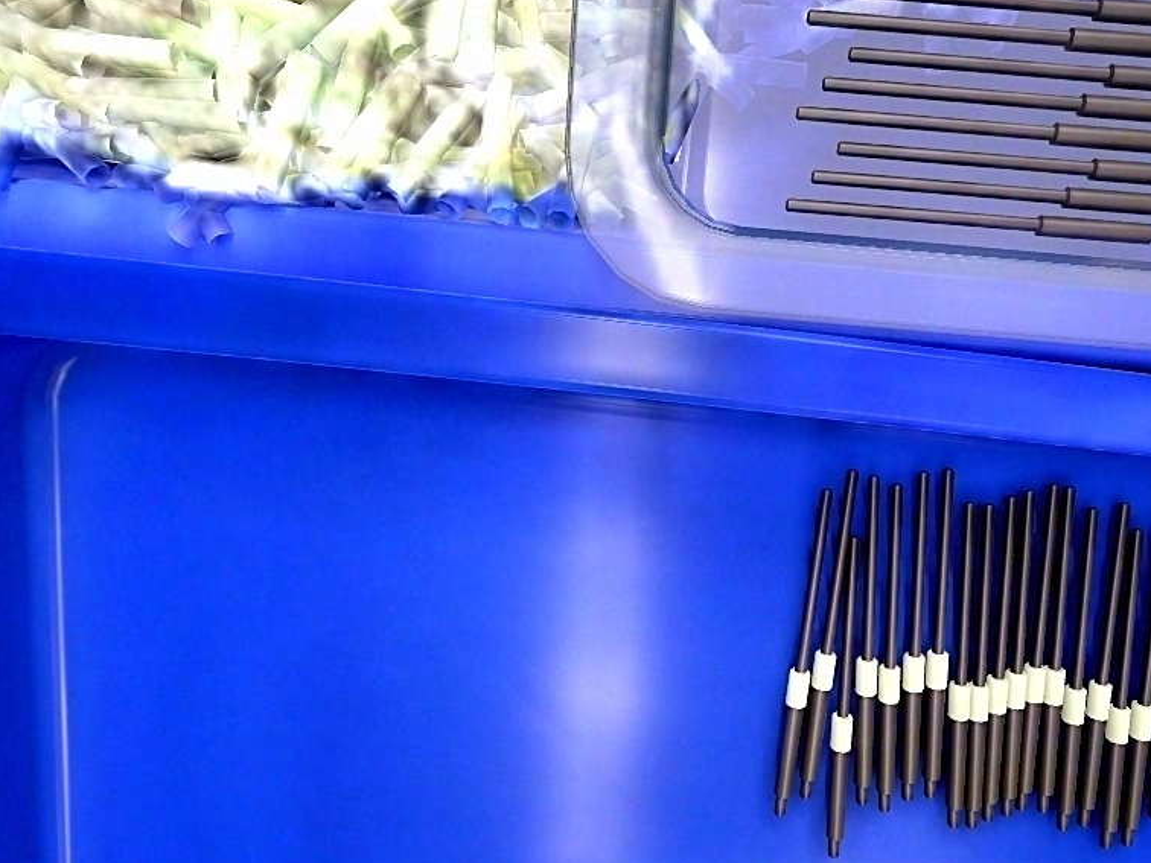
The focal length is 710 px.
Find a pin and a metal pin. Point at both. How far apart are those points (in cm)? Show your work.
Pin: at (1031, 699), depth ~ 18.4 cm
Metal pin: at (1125, 198), depth ~ 15.8 cm
Gap across the image ~ 12.1 cm
Depth gap = 18.4 - 15.8 = 2.6 cm
Straight-line distance = sqrt(gap across the image**2 + depth gap**2) = sqrt(12.1**2 + 2.6**2) = 12.4 cm
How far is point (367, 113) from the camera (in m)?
0.14
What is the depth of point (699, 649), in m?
0.19
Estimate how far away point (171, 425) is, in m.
0.17
